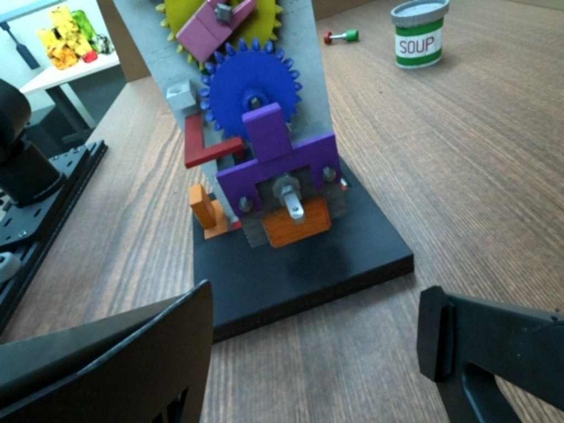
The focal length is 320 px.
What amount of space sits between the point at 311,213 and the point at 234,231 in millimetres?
99

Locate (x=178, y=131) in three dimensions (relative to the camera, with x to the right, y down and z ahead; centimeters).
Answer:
(-16.9, -13.0, 52.9)

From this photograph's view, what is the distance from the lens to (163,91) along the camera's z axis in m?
0.225

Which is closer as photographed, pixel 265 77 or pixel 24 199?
pixel 265 77

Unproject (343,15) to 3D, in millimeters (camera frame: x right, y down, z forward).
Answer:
(149, -470, 775)

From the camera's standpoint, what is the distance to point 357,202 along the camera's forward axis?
271 mm

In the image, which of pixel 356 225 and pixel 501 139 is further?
pixel 501 139

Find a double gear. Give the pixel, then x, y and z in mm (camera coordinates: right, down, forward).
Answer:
(243, 78), at (-23, -78, 188)

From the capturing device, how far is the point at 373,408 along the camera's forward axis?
0.588ft

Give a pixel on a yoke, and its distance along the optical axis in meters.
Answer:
(272, 123), 0.163 meters

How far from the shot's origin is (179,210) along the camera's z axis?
0.366 meters

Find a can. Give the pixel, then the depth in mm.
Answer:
[419, 14], 418 mm

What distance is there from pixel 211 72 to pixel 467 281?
8.30 inches

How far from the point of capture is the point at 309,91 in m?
0.248

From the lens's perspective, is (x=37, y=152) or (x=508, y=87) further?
(x=37, y=152)

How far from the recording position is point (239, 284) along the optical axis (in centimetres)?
24.1

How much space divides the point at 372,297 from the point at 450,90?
311mm

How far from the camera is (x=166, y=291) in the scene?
0.929 ft

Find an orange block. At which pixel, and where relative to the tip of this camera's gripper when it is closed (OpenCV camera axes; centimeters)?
(203, 204), offset (-7.5, -2.9, 21.0)

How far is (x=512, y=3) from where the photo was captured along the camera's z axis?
0.555m

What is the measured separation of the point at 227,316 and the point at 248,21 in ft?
0.625
